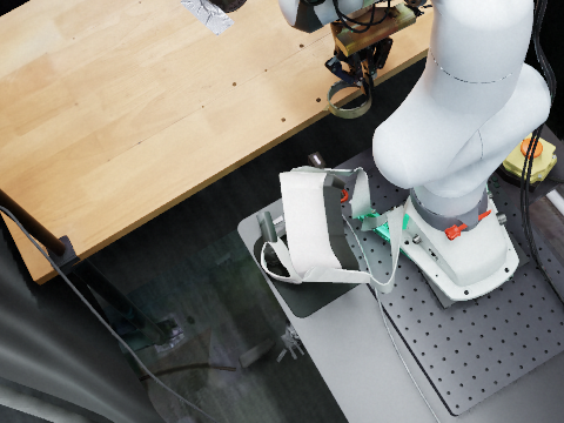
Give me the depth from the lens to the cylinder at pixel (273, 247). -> 1.37 m
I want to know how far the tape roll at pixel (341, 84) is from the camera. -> 1.45 m
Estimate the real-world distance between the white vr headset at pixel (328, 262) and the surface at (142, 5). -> 0.78 m
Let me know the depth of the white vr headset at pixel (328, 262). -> 1.20 m
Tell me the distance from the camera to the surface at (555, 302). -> 1.31 m
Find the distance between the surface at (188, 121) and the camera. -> 1.52 m
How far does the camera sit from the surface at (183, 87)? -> 1.55 m
